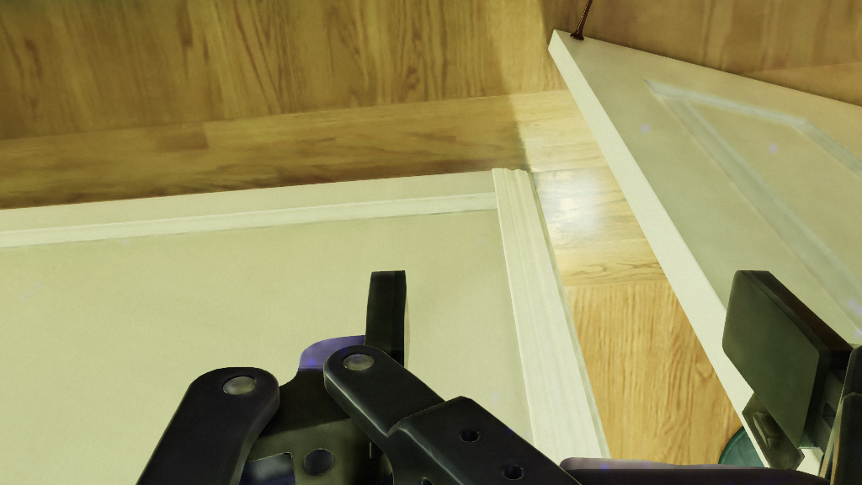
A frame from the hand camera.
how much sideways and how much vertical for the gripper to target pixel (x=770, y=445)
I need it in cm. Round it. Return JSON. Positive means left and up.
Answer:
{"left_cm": -16, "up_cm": -17}
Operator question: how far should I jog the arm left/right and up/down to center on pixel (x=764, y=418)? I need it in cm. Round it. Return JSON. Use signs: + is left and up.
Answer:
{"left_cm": -16, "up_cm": -16}
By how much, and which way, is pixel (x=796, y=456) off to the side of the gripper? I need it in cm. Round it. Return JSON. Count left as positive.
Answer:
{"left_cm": -16}
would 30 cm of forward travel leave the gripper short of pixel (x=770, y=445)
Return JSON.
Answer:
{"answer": false}
